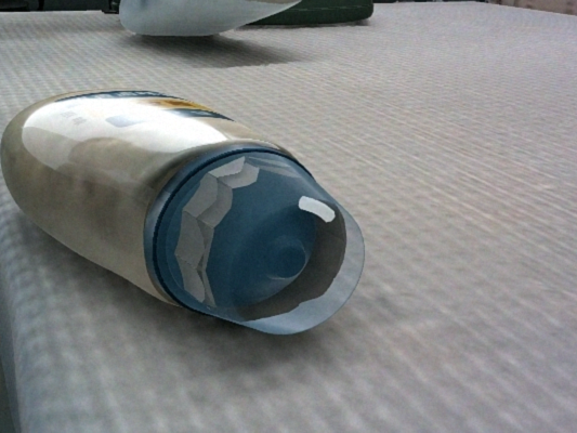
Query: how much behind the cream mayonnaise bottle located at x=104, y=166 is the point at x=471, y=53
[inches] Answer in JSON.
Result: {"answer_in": 19.1}
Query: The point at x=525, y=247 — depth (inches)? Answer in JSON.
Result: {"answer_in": 11.1}
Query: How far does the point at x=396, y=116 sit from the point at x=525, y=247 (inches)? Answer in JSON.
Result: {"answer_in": 8.0}
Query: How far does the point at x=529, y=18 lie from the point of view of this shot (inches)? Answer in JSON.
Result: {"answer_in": 39.0}
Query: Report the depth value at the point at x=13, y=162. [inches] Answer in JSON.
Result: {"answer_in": 10.5}
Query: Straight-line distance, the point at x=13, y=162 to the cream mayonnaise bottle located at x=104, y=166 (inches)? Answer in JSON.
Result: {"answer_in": 2.0}
